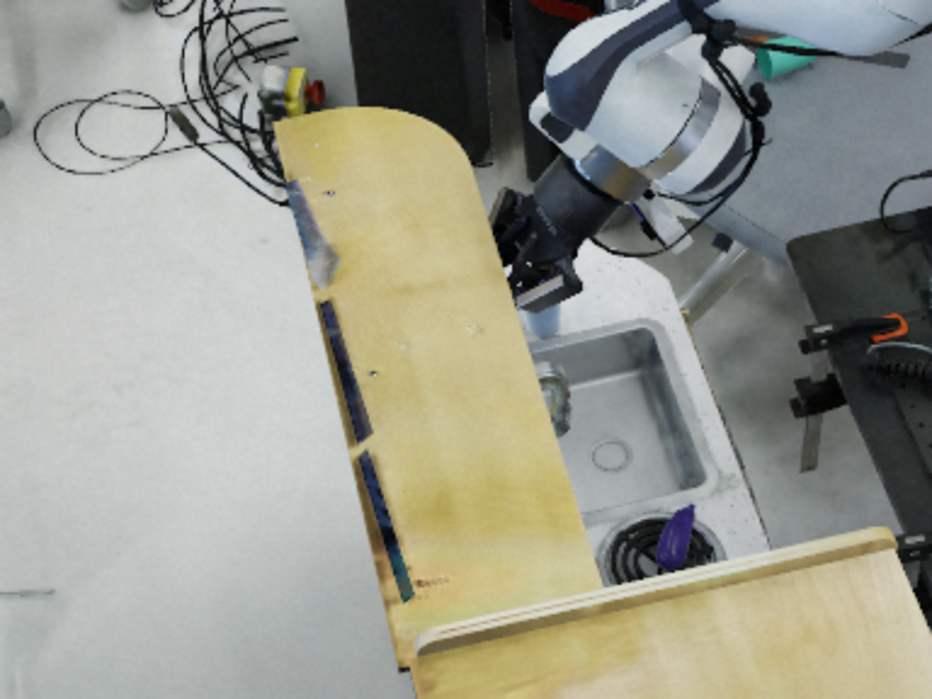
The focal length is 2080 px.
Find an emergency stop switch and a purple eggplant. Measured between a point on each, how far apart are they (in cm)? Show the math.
Emergency stop switch: pixel (275, 100), depth ≈ 338.9 cm
Purple eggplant: pixel (673, 540), depth ≈ 211.2 cm
Offset across the image ≈ 73.9 cm
Depth offset = 338.9 - 211.2 = 127.7 cm
Straight-line distance = √(offset across the image² + depth offset²) = √(73.9² + 127.7²) = 147.5 cm
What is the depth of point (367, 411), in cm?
180.4
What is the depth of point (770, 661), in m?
1.58
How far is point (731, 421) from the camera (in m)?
2.93
